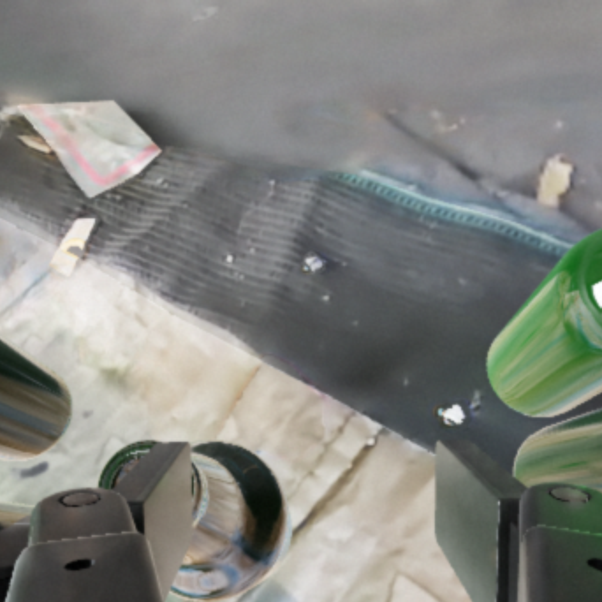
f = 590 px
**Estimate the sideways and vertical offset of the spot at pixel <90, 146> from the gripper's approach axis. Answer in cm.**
17.5 cm to the left and 16.1 cm up

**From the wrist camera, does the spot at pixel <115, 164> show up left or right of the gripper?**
left

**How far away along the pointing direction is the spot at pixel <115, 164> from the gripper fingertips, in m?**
0.372 m

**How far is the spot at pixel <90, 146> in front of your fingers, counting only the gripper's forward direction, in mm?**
378 mm

